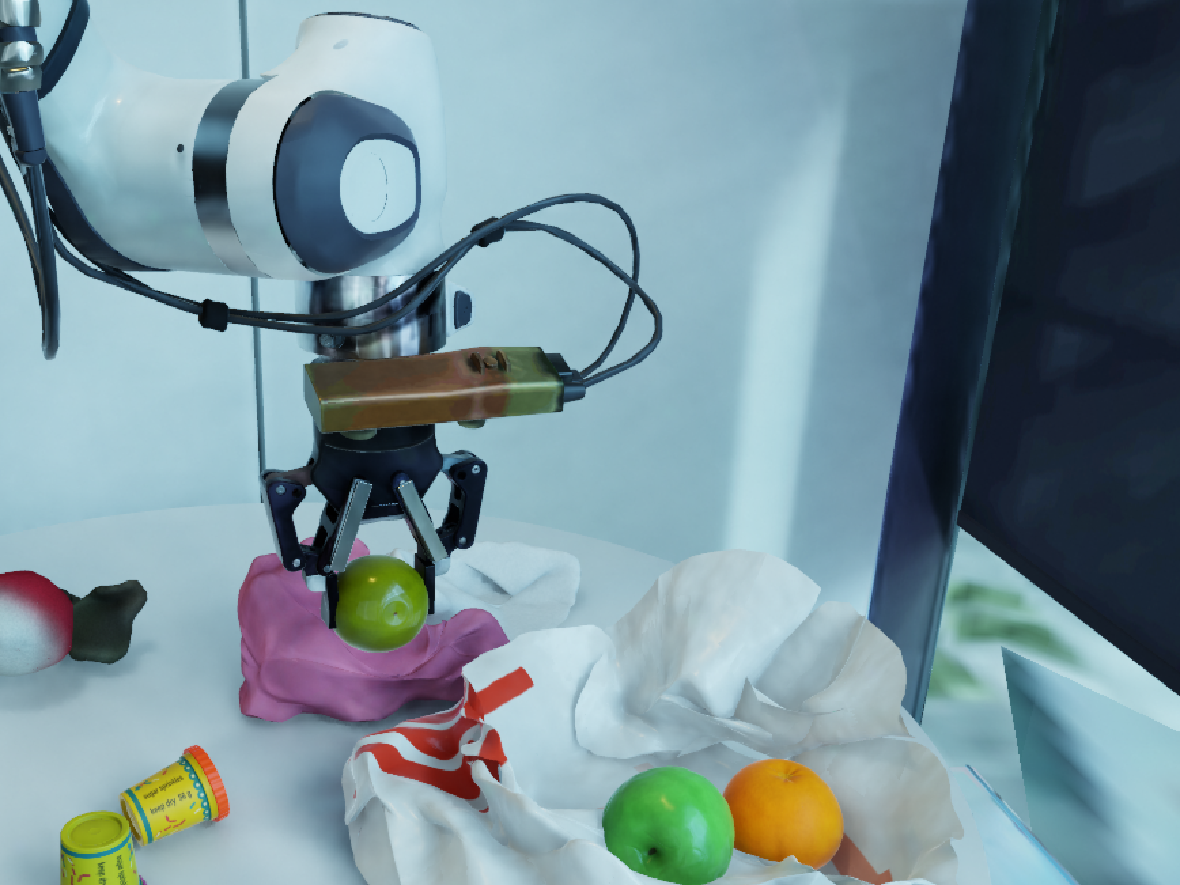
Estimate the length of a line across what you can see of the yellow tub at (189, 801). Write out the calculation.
True span: about 3.9 cm
Edges: (153, 774), (181, 830)
Span in the image = sqrt((181 - 153)^2 + (830 - 774)^2) = 63 px
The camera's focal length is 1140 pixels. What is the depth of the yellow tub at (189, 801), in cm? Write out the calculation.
Depth = focal length * true span / span in the image = 1140 * 3.9 / 63 = 70.6 cm
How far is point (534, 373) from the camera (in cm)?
62.3
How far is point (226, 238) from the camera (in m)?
0.546
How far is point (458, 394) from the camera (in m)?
0.601
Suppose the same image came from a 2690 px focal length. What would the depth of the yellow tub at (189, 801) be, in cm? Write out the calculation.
Depth = focal length * true span / span in the image = 2690 * 3.9 / 63 = 166.5 cm
